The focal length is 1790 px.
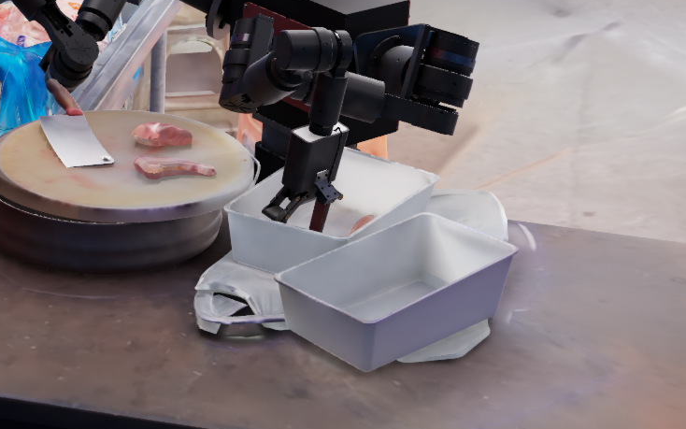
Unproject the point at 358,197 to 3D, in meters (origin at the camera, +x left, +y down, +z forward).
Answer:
(-0.026, -0.029, 3.054)

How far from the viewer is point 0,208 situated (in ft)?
9.212

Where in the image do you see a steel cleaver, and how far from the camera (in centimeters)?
(64, 135), 299.0 centimeters

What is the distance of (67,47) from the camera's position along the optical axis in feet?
10.795

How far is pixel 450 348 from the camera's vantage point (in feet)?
8.690

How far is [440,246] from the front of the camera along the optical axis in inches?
110.70

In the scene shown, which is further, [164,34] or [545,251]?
[164,34]

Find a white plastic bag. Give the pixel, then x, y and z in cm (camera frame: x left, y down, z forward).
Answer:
[210, 320], at (19.5, 15.6, 263.3)

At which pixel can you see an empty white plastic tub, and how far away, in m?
(377, 323), 2.501 m

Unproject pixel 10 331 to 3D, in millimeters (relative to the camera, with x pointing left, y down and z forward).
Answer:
(488, 172, 2610)

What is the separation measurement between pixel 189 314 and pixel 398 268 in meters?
0.347

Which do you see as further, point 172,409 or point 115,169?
point 115,169

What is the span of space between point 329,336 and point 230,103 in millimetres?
534

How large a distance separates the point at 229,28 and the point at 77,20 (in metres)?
0.344

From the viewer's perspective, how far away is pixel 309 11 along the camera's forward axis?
3282 mm

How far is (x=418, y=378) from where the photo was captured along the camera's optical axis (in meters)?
2.575

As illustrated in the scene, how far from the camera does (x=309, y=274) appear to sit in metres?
2.672

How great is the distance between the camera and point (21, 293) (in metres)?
2.717

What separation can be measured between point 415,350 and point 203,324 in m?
0.317

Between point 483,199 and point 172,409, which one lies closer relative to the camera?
point 172,409
